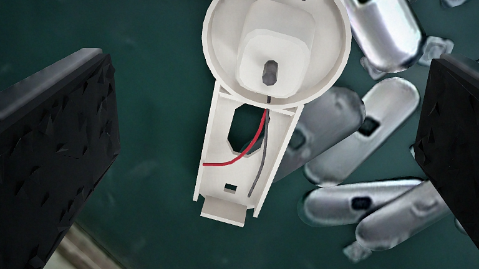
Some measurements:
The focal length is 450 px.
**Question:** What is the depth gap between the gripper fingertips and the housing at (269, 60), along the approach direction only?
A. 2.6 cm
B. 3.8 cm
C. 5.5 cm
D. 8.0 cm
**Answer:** A. 2.6 cm

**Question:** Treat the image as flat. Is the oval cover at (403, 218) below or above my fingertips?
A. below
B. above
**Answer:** A. below

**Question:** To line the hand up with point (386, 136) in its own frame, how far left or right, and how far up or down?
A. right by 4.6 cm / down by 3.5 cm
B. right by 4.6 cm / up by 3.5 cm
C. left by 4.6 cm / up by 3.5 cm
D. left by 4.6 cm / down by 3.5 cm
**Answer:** A. right by 4.6 cm / down by 3.5 cm

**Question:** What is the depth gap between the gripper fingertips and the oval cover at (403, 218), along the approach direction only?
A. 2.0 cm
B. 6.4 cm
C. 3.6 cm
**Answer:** B. 6.4 cm

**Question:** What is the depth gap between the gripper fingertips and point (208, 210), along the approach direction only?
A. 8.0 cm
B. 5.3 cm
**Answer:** B. 5.3 cm

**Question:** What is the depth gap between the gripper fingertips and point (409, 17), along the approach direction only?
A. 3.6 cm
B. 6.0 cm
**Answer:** B. 6.0 cm

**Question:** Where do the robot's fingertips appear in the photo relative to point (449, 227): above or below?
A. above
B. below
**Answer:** A. above

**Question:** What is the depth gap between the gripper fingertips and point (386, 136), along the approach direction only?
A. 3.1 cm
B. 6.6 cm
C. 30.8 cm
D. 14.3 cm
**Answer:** B. 6.6 cm

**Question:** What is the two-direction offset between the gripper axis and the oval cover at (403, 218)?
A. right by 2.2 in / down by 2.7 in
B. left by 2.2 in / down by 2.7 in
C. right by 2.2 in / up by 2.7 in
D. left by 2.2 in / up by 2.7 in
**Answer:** A. right by 2.2 in / down by 2.7 in

